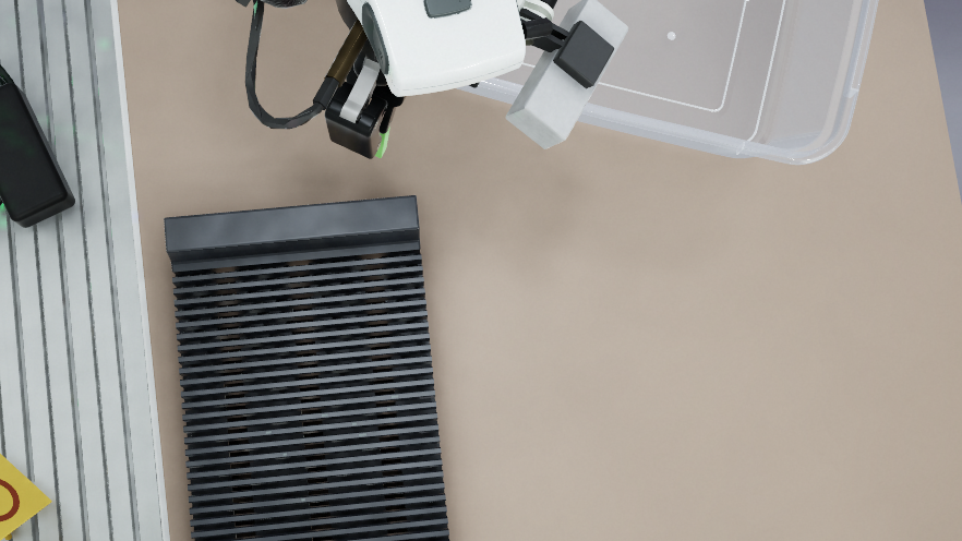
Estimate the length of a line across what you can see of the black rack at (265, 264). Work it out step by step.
Physical size: about 17.7 cm
Edge pixels: (186, 433), (436, 411)
Size in the image = sqrt((436 - 186)^2 + (433 - 411)^2) = 251 px
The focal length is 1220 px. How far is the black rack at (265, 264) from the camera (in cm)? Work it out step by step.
Depth = focal length * physical size / size in the image = 1220 * 17.7 / 251 = 86.0 cm
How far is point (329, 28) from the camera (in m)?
0.914
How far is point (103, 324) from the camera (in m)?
1.008
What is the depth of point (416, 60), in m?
0.538
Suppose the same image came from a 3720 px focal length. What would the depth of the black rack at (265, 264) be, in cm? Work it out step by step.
Depth = focal length * physical size / size in the image = 3720 * 17.7 / 251 = 262.3 cm
